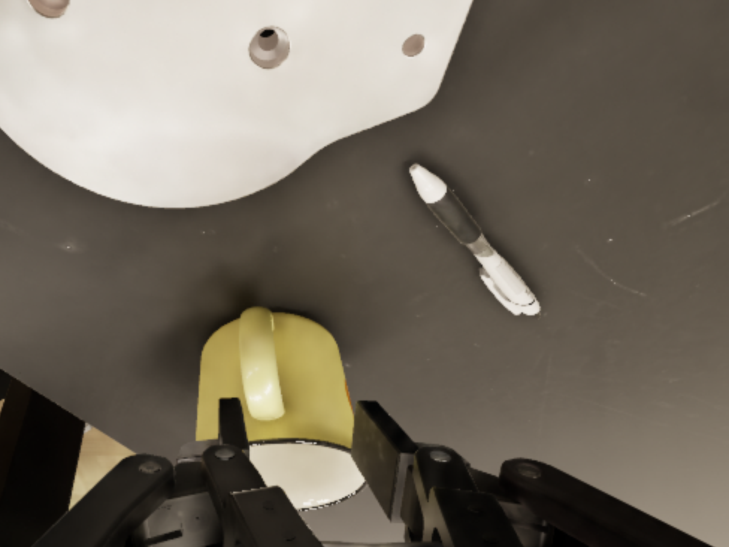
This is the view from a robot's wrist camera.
(1) Okay, the surface at (610, 304) versus the white pen seen at (499, 274): which one's closer to the camera?
Solution: white pen seen at (499, 274)
(2) Q: distance between the surface at (502, 259) and the surface at (268, 102)? In cm, please. Roughly is fine.
Solution: 15
(3) Measure how far the surface at (305, 87) and the white pen seen at (499, 274) are from each other. In cm, please. Roughly is fine.
Solution: 15
(4) Verify: the surface at (268, 102) has smaller depth from the camera than the surface at (257, 462). Yes or no?
Solution: yes
(5) Depth of the surface at (664, 178) from the viewer? In cm, please. Roughly is fine.
Solution: 27
(6) Does the surface at (305, 87) or the surface at (451, 94) sit farther from the camera?
Solution: surface at (451, 94)
(7) From this vantage point, how far off is the surface at (502, 259)? In cm, please. Roughly is fine.
Solution: 28
